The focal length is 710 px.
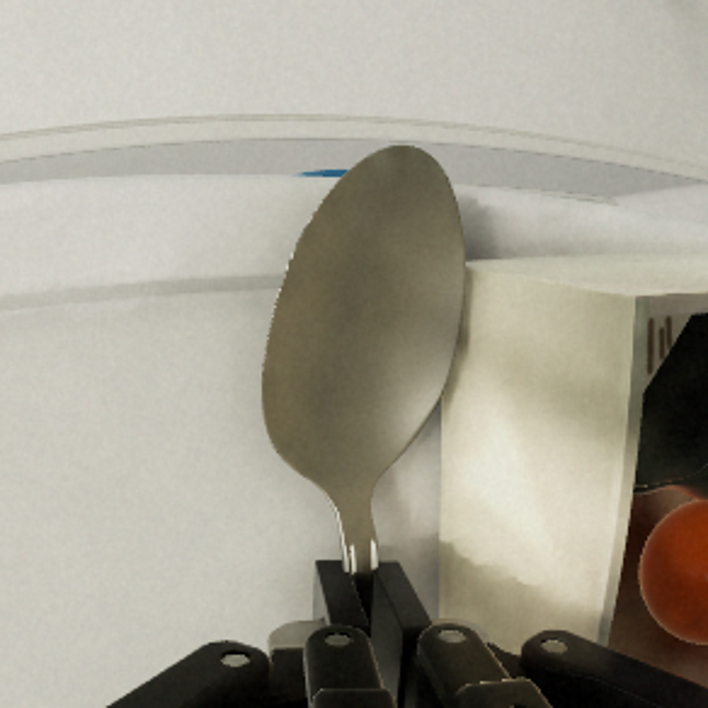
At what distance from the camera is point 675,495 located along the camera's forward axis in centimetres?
23.5

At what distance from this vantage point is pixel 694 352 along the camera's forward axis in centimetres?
16.4

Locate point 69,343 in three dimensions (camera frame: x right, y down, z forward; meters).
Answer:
(-0.057, -0.004, 0.136)

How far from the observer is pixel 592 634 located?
0.136 m

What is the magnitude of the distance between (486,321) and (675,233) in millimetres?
98

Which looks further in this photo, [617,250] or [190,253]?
[617,250]

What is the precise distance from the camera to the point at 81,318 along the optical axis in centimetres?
13.7

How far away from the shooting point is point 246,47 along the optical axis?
0.269 metres

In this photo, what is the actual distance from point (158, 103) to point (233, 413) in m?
0.155

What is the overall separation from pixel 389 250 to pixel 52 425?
0.080 meters

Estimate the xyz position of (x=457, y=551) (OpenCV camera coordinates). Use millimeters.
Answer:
(28, 51, 182)

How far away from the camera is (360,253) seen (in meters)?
0.150

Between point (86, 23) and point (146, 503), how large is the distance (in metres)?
0.191

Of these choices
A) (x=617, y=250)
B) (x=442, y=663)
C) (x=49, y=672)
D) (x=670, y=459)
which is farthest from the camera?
(x=617, y=250)

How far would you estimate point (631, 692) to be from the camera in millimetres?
102

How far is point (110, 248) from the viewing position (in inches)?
5.23

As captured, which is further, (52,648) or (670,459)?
(670,459)
